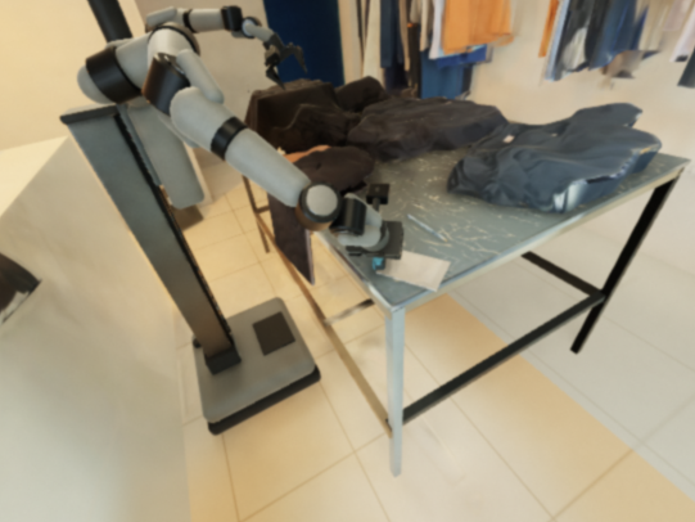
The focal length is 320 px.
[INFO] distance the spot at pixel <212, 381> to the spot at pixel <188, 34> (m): 1.196
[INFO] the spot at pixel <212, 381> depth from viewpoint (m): 1.284
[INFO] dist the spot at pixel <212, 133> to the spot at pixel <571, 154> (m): 0.888
